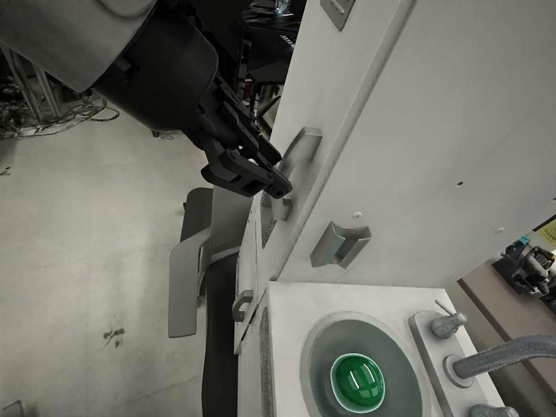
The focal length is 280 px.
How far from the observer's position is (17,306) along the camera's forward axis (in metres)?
1.044

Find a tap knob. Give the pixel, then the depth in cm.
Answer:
(446, 329), 35.8 cm

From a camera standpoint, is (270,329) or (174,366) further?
(174,366)

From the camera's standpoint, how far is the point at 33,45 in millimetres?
133

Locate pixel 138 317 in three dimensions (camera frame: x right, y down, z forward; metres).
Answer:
(-0.566, 0.443, 1.118)

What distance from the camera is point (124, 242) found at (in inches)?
51.81

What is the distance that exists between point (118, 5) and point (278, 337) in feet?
1.106

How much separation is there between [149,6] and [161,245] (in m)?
1.348

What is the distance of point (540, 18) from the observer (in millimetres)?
167

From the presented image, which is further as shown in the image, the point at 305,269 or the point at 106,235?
the point at 106,235

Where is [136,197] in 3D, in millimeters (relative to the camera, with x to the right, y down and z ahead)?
(-769, -58, 1501)

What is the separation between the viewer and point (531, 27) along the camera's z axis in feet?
0.559

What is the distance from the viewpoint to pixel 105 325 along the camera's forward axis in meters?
1.072

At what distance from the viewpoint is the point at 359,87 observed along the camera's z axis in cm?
19.4

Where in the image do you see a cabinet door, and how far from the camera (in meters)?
(249, 283), 0.553 meters

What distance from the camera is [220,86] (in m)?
0.220

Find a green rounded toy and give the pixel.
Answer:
(353, 389)

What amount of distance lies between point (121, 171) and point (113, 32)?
5.514ft

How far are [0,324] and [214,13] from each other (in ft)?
4.573

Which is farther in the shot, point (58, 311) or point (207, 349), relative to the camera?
point (58, 311)

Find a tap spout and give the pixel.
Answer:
(512, 347)
